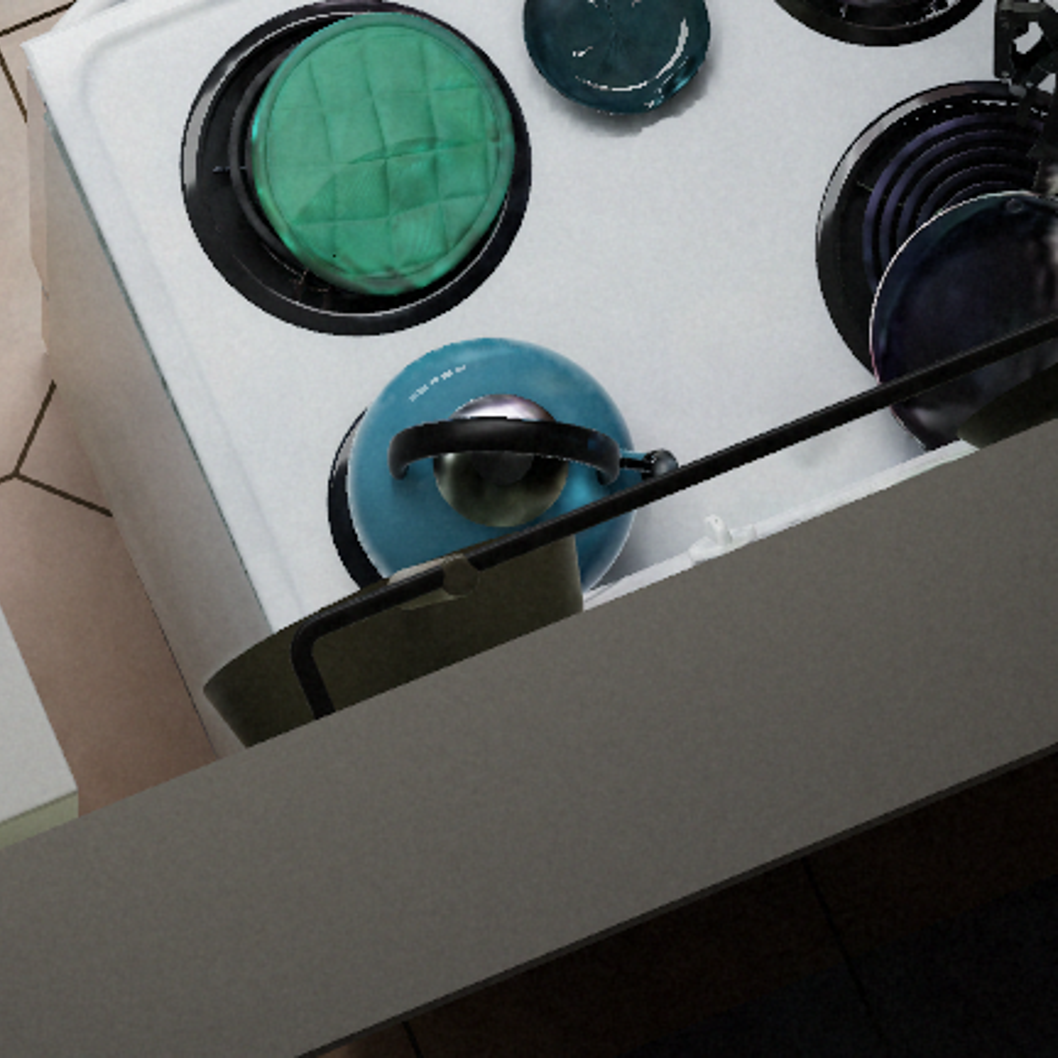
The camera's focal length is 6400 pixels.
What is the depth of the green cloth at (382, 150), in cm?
468.7
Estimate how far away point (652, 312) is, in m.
4.495
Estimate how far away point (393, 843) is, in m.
3.153
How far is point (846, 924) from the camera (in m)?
5.327
